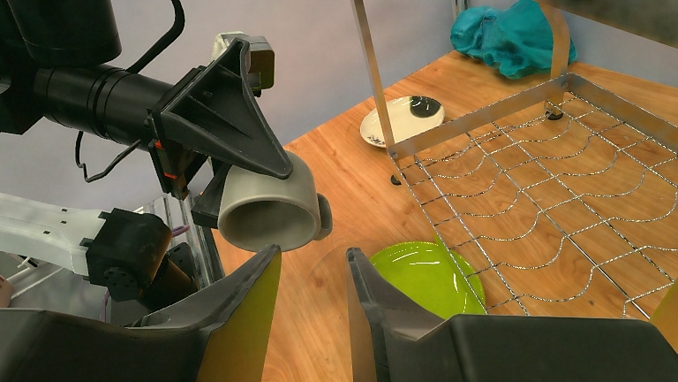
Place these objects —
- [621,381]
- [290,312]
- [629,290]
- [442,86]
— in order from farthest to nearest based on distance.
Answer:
[442,86] → [290,312] → [629,290] → [621,381]

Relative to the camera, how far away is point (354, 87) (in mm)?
835

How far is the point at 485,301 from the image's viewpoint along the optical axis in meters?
0.39

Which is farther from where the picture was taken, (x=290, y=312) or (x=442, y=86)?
(x=442, y=86)

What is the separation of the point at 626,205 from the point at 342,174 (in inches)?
15.19

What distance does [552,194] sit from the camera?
1.521 ft

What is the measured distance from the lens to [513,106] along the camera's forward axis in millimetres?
513

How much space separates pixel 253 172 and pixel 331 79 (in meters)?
0.62

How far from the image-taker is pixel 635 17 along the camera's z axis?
83mm

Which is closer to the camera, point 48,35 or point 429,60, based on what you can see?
point 48,35

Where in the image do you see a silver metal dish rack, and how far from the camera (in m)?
(632,15), 0.084 m

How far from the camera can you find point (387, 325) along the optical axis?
0.07m

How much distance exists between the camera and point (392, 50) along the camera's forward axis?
2.731 ft

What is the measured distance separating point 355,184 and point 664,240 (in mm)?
385

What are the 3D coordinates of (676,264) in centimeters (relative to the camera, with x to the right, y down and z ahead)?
(33.8, 7.4, 36.1)

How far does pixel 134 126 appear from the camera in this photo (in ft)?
0.85

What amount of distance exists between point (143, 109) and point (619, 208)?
50.1cm

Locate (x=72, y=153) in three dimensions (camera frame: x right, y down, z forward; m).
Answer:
(-0.473, -0.067, 0.641)

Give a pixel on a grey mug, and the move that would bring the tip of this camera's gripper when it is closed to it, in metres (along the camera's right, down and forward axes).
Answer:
(266, 221), offset (-0.045, 0.003, 0.130)
